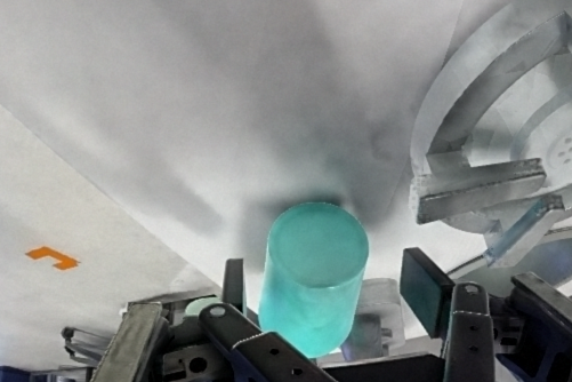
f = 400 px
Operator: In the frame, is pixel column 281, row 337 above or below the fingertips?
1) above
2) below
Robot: 2) below
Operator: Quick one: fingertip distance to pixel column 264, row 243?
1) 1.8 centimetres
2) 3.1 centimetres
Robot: 2) 3.1 centimetres
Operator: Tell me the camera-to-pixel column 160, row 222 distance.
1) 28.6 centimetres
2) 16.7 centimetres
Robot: 2) 16.7 centimetres
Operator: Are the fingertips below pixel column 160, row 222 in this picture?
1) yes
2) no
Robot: 1) yes
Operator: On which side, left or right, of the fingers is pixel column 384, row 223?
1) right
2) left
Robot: 1) right
